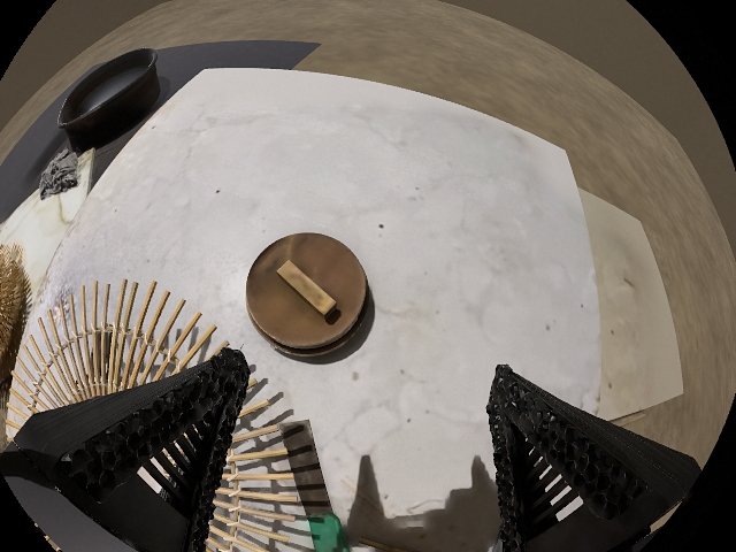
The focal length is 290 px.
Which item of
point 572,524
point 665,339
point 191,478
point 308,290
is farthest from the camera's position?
point 665,339

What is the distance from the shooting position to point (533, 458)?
0.207ft

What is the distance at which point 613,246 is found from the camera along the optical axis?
0.581 meters

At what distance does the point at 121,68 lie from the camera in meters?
0.618

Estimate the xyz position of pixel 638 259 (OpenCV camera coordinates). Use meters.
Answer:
(0.807, -0.050, 0.584)

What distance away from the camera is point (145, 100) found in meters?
0.595

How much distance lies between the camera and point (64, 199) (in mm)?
457

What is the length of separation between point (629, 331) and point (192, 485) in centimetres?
81.1

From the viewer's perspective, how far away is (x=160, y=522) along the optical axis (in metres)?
0.039

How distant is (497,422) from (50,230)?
3.181ft

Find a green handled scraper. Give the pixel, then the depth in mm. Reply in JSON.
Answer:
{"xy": [336, 542], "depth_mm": 173}

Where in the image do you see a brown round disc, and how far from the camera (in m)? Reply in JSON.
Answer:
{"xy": [297, 283], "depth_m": 0.231}

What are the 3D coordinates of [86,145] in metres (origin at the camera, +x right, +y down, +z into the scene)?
(-0.902, -0.419, 0.531)

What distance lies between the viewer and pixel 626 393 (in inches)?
16.48

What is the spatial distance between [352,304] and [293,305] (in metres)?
0.050

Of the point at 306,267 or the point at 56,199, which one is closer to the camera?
the point at 306,267

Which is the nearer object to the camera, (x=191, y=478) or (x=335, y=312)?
(x=191, y=478)

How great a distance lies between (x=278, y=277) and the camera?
0.806 ft

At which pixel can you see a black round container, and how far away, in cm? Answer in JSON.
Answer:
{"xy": [120, 105], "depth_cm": 51.6}

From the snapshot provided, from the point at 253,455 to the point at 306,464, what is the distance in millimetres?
66
